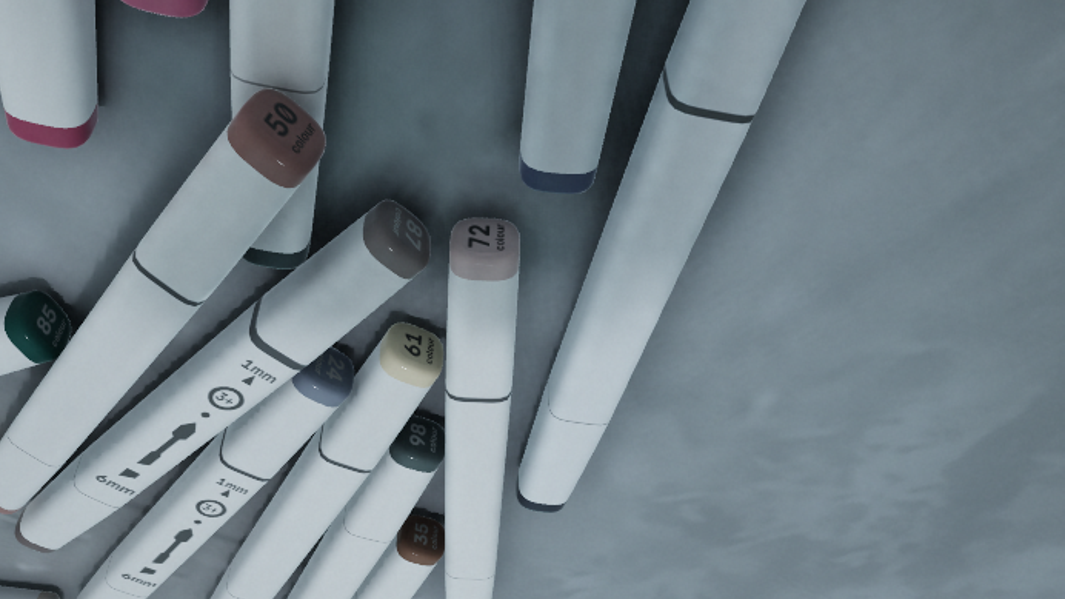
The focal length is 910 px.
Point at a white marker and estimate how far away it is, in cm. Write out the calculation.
Pixel: (611, 327)
Opposite edges: (583, 282), (659, 317)
Size in the image = sqrt((659 - 583)**2 + (317 - 282)**2) = 84 px
Real size ~ 1.7 cm
Depth = focal length * real size / size in the image = 910 * 1.7 / 84 = 18.4 cm
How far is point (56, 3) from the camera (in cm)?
12.9
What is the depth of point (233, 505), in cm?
22.7
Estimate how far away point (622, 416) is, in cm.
21.9
